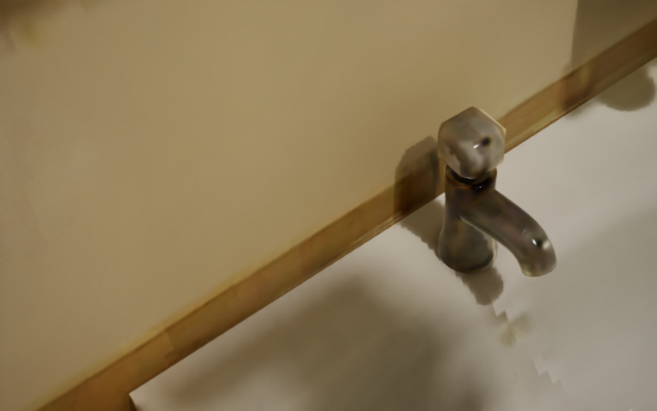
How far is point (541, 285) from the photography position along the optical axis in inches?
28.77

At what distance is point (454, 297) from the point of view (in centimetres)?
70.2

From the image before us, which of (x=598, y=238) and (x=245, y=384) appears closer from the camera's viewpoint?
(x=245, y=384)

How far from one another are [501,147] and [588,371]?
0.758ft

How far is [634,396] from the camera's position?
770mm

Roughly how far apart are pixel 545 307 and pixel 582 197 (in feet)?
0.278

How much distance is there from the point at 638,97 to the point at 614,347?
0.640 ft

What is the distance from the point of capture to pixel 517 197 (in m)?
0.748

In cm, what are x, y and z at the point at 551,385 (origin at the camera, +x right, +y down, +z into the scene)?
(16.5, 13.3, 75.7)

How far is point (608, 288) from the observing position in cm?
76.0

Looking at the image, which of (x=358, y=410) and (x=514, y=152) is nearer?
(x=358, y=410)

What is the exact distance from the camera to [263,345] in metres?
0.686

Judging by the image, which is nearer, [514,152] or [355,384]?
[355,384]

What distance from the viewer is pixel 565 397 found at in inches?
29.98

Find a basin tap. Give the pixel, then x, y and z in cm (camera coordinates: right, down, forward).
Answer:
[470,245], at (9.6, 2.7, 69.1)

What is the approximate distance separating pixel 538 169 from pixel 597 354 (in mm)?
146

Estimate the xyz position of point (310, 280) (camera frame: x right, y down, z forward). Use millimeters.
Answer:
(-12, 52, 716)

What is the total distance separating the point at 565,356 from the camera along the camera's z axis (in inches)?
29.85
